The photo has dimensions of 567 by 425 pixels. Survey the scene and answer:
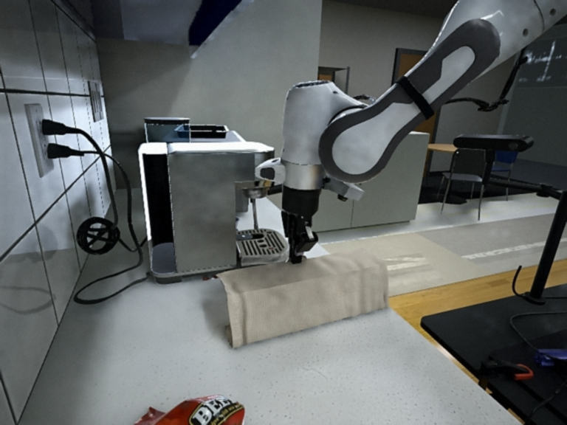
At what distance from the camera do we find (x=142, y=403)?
17.61 inches

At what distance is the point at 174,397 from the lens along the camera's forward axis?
45.8 centimetres

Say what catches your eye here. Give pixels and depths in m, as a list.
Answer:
- silver espresso machine (207, 172): 0.684 m
- drip tray grid (282, 240): 0.878 m
- black power cord (83, 302): 0.623 m
- beige cloth (323, 300): 0.621 m
- black tray (221, 133): 1.166 m

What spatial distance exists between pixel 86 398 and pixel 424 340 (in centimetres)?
55.1

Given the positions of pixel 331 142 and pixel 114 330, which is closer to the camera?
pixel 331 142

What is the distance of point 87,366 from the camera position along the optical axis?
19.89 inches

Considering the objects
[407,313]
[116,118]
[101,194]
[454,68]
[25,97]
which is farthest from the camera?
[407,313]

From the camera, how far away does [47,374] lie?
0.488 m

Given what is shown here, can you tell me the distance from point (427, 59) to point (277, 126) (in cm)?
130.0

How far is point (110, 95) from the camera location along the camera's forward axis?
135.3cm

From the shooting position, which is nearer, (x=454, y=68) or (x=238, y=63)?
(x=454, y=68)

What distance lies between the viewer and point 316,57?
63.43 inches

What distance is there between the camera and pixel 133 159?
1461 millimetres

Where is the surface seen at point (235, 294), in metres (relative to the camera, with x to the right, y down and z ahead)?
(-0.084, 0.144, 0.569)

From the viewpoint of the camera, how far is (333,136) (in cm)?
44.0

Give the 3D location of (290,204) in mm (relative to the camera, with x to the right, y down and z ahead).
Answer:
(13, -16, 595)

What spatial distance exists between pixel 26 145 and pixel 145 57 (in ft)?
3.350

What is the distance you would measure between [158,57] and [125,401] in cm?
134.5
